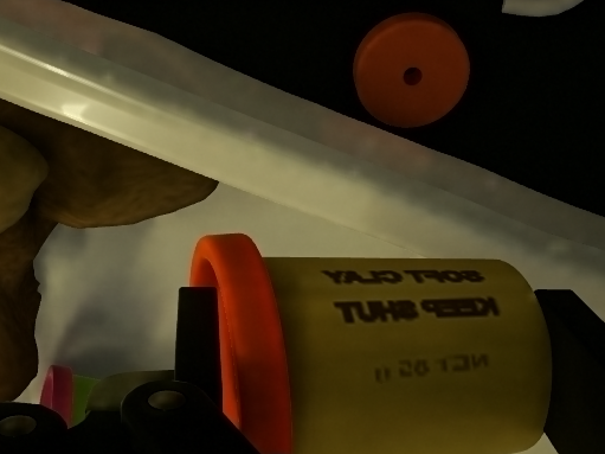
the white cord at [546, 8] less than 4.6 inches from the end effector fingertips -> no
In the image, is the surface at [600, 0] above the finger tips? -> Yes.
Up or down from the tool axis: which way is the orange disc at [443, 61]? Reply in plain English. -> In the tool frame, pointing straight at the orange disc at [443, 61] requires the gripper to move up.
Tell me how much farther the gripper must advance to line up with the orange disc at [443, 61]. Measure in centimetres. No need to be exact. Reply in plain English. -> Counting only the direction the gripper points, the orange disc at [443, 61] is ahead of the jaw tips by 14 centimetres.
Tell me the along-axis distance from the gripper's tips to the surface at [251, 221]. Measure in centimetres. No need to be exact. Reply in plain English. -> Ignoring sideways offset, the surface at [251, 221] is ahead of the fingertips along the tool axis by 17 centimetres.
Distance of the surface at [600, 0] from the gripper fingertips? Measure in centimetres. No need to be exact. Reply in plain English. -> The gap between the jaw tips and the surface at [600, 0] is about 18 centimetres.
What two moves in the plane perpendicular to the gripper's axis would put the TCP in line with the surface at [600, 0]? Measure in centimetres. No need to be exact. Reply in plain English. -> In the gripper frame, pointing the fingers straight at the surface at [600, 0] calls for a shift of 10 centimetres to the right and 4 centimetres up.
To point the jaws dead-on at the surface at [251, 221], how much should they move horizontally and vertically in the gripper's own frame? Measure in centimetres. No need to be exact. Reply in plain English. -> To line the gripper up with the surface at [251, 221] in its own frame, it should move 1 centimetre to the left and 4 centimetres down.
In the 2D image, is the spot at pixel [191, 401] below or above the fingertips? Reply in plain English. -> The spot at pixel [191, 401] appears below the fingertips in the 2D image.
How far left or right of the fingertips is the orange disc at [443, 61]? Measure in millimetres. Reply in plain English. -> The off-center distance of the orange disc at [443, 61] from the gripper centerline is 48 millimetres to the right.
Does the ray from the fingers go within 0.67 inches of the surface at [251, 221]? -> no
